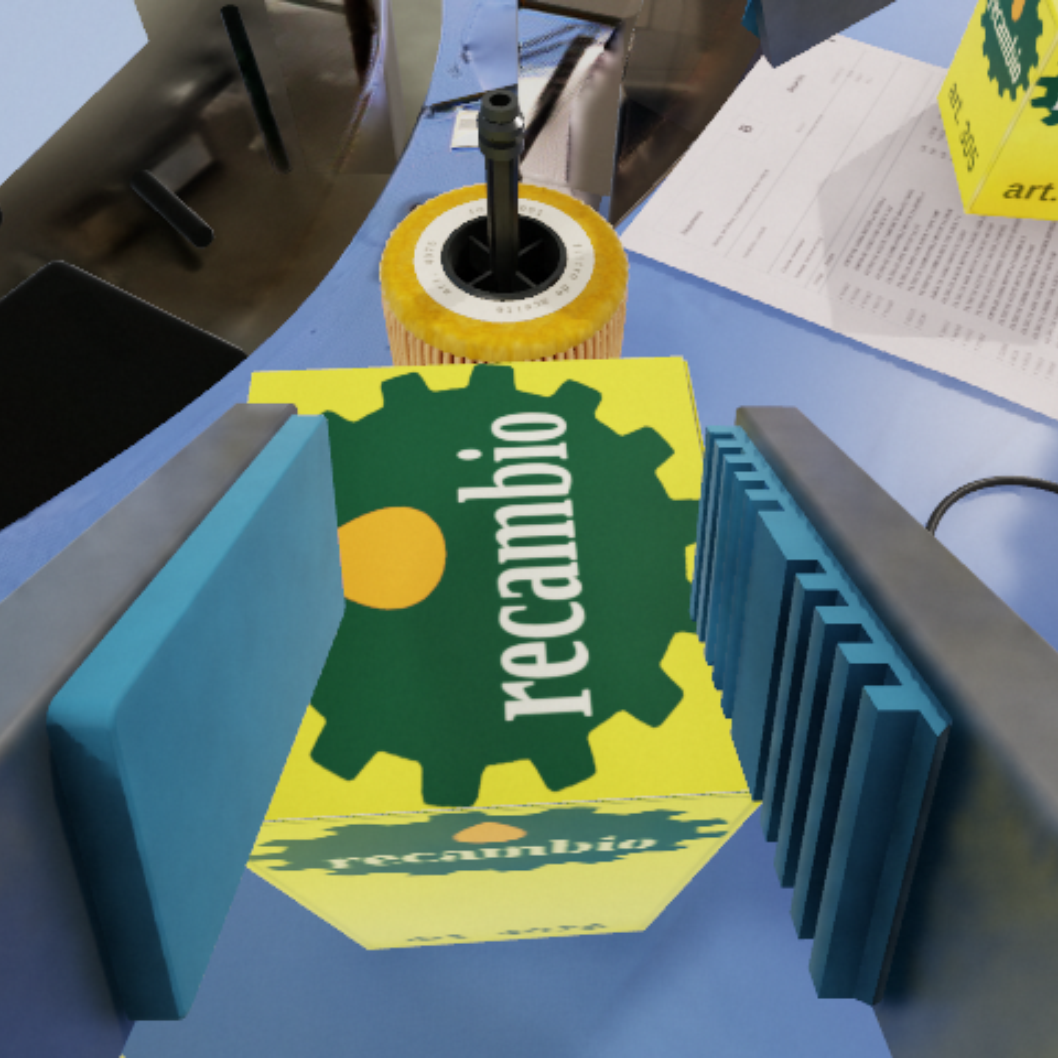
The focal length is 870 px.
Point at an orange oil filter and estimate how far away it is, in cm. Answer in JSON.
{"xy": [441, 283], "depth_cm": 22.1}
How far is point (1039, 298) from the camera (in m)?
0.35
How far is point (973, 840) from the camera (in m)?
0.04
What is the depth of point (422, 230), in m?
0.23
